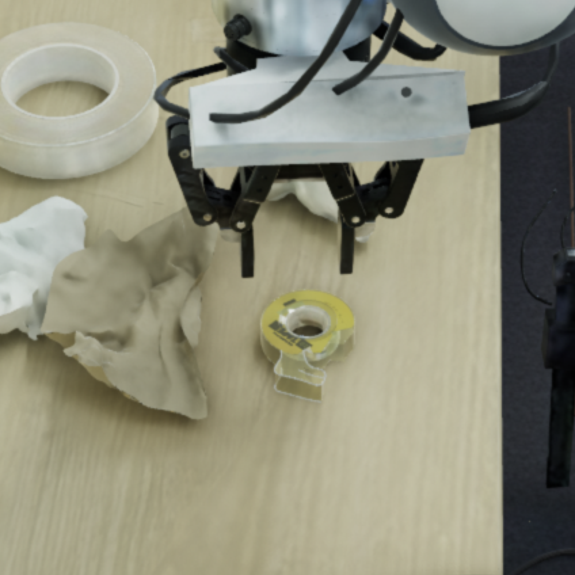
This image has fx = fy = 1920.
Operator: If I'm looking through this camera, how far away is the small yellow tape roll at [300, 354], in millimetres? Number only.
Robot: 1118
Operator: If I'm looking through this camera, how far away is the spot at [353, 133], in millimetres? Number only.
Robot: 902
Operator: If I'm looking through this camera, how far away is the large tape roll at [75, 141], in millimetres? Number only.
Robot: 1240
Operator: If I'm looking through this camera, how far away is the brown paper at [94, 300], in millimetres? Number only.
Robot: 1145
